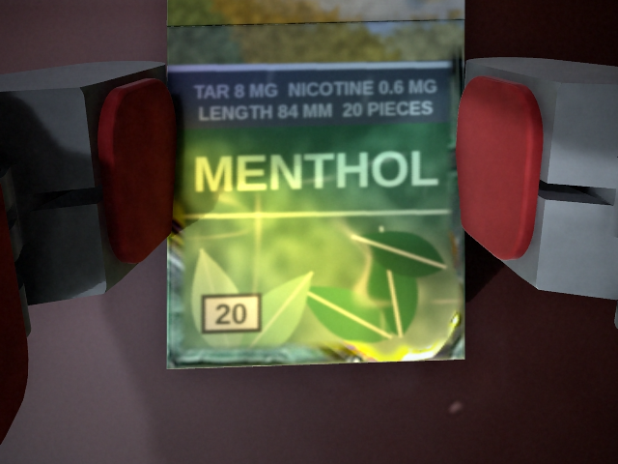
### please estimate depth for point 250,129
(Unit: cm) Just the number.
13.6

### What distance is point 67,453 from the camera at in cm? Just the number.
16.8

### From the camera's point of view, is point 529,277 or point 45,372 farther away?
point 45,372

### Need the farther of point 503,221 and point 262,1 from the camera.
point 262,1

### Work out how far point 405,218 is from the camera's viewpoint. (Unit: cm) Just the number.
13.6

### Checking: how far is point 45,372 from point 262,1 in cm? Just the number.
10.5

